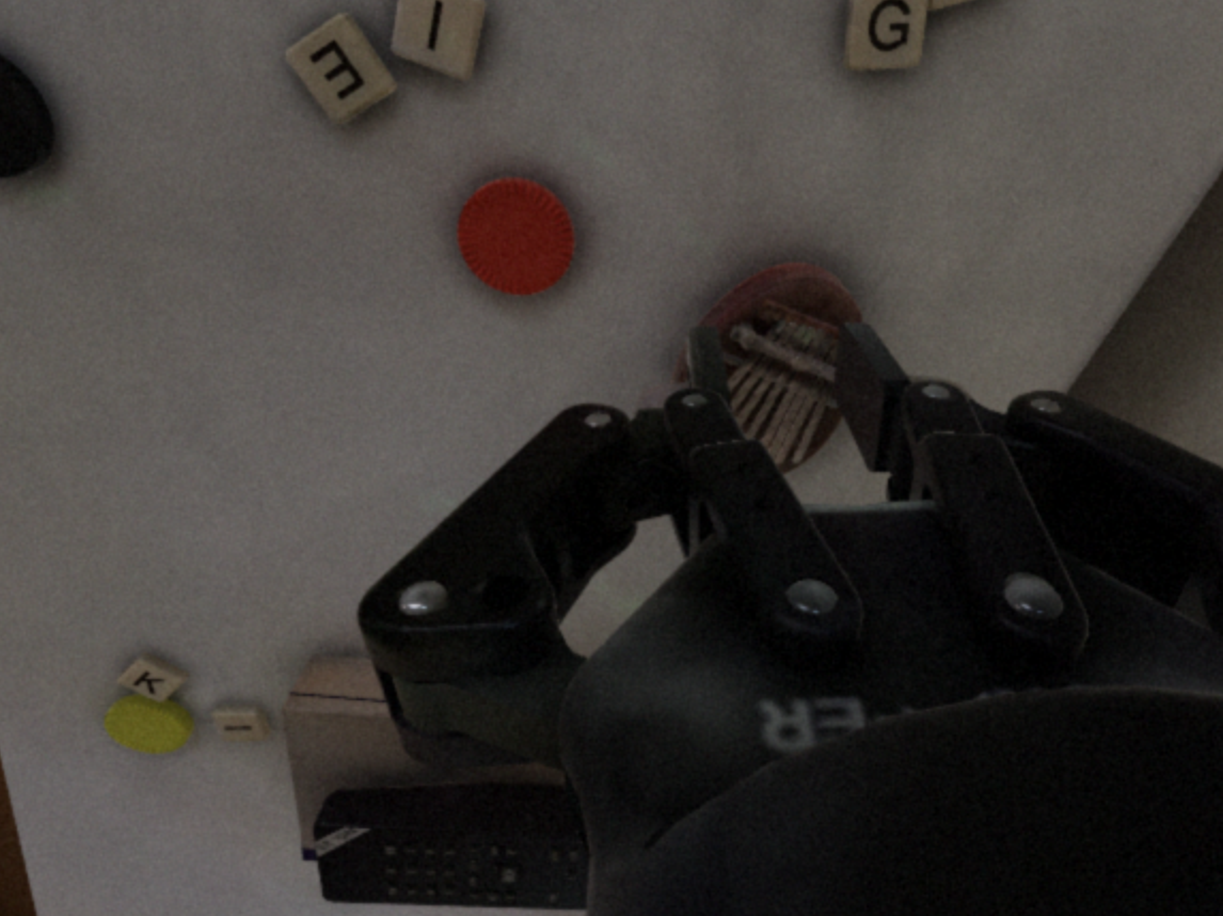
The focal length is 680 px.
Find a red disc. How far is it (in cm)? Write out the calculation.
Pixel: (530, 229)
Edges: (456, 235), (574, 235)
Size in the image = 574 - 456 = 118 px
Actual size ≈ 3.3 cm
Depth = focal length × actual size / size in the image = 680 × 3.3 / 118 = 19.0 cm
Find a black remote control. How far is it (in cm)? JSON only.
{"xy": [419, 848], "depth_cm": 26.1}
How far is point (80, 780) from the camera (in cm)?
31.3
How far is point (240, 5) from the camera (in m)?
0.166
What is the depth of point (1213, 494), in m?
0.100
